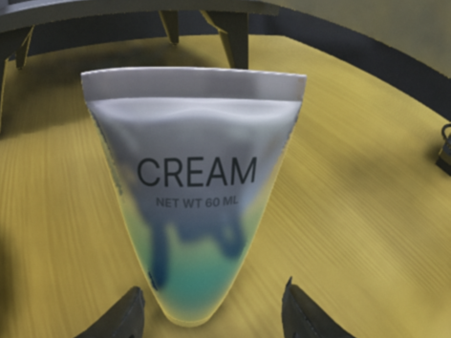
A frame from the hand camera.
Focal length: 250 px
<question>Tell me the horizontal and vertical moves to align the end effector with the point at (41,104).
(a) left by 9.2 in, then up by 1.8 in (b) right by 9.2 in, then down by 1.8 in (c) left by 9.2 in, then down by 1.8 in (d) right by 9.2 in, then up by 1.8 in</question>
<answer>a</answer>
<question>In the image from the wrist camera, what shift lines the gripper up on the point at (311,111)?
(a) right by 5.3 in, then down by 1.0 in (b) left by 5.3 in, then down by 1.0 in (c) right by 5.3 in, then up by 1.0 in (d) left by 5.3 in, then up by 1.0 in</question>
<answer>c</answer>
<question>My hand camera: how far up or down to the point at (431,288) from my aim?
(a) down by 2.4 in (b) up by 2.4 in</question>
<answer>a</answer>
<question>How much left-right adjustment before the fingers are lined up with the point at (431,288)?
(a) left by 6.7 in (b) right by 6.7 in</question>
<answer>b</answer>
<question>Would the point at (41,104) remain out ahead of the end effector after it moves 13 in forward?
(a) Yes (b) No</question>
<answer>b</answer>
<question>Along the gripper's forward direction, how far do the fingertips have left to the point at (431,288) in inches?</question>
<answer>0.7 in</answer>
